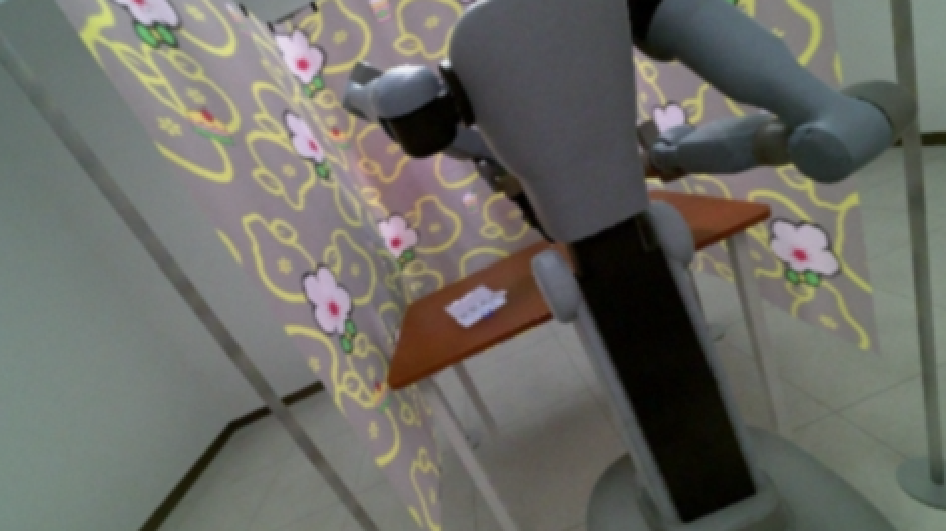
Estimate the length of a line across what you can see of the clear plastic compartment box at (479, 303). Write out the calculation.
Physical size ≈ 14.9 cm
Opposite edges: (455, 318), (500, 290)
Size in pixels = √((500 − 455)² + (318 − 290)²) = 53 px
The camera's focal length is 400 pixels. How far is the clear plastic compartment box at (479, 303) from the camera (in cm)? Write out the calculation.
Distance = focal length × physical size / size in pixels = 400 × 14.9 / 53 = 112.5 cm
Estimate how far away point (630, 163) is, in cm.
61.9
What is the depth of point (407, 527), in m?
1.535
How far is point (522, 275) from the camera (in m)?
1.245
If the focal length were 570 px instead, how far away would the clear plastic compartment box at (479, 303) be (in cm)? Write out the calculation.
Distance = focal length × physical size / size in pixels = 570 × 14.9 / 53 = 160.2 cm
